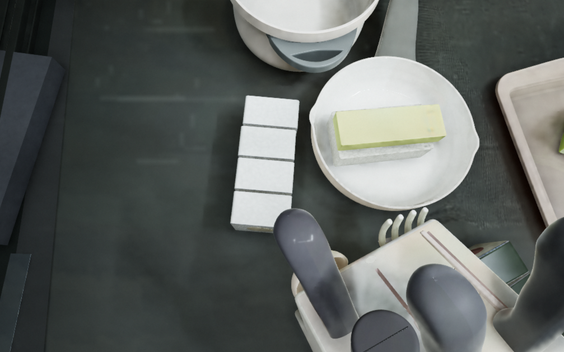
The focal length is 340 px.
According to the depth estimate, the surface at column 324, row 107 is 26.7 centimeters from the camera.
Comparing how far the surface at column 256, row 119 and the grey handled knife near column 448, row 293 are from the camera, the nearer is the grey handled knife near column 448, row 293.
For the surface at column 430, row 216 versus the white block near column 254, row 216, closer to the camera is the white block near column 254, row 216.
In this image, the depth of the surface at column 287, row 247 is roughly 9.6 centimeters.
